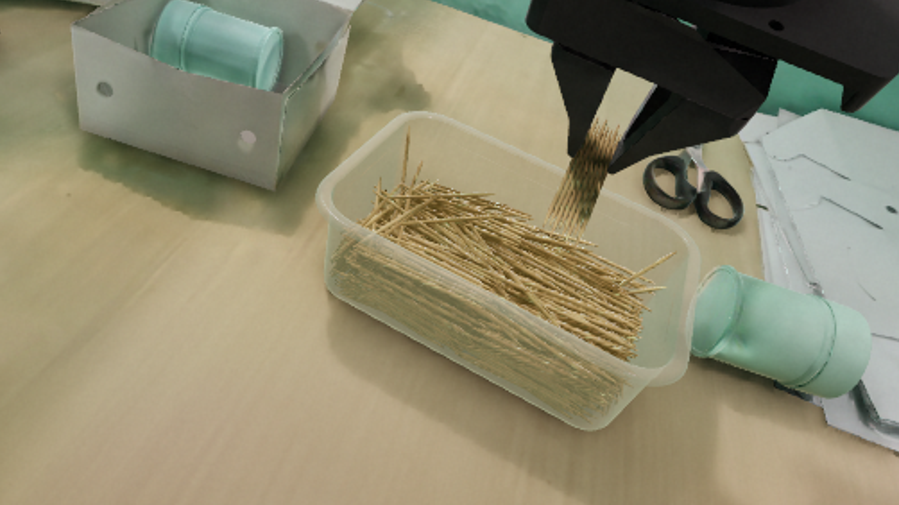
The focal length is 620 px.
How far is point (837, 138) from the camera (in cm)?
55.2
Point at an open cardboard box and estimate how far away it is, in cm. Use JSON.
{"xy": [147, 92], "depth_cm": 32.2}
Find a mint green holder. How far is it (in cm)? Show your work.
Position in the image: (788, 326)
Opposite edges: (766, 375), (795, 290)
Size in the image = sqrt((795 - 766)^2 + (375 - 290)^2) = 90 px
Actual size: about 4.5 cm
Distance from the camera = focal length * actual size / size in the image = 620 * 4.5 / 90 = 31.0 cm
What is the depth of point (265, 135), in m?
0.326
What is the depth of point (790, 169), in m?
0.511
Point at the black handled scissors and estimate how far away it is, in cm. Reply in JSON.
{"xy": [665, 199], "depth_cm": 43.0}
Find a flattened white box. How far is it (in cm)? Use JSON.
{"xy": [754, 149], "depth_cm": 53.8}
